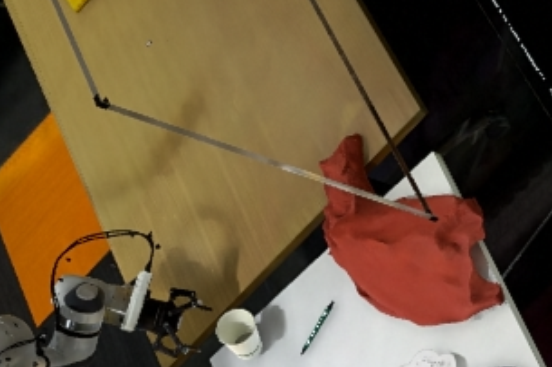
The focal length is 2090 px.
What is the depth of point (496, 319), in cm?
432.5
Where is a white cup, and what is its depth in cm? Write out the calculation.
Location: (232, 324)
Endpoints: (223, 314), (260, 351)
Size in pixels = √((260 - 223)² + (351 - 314)²) = 52 px
Physical size ≈ 12.1 cm
Depth = focal length × physical size / size in pixels = 2090 × 12.1 / 52 = 486.3 cm
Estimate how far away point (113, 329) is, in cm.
613.0
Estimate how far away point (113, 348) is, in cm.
611.0
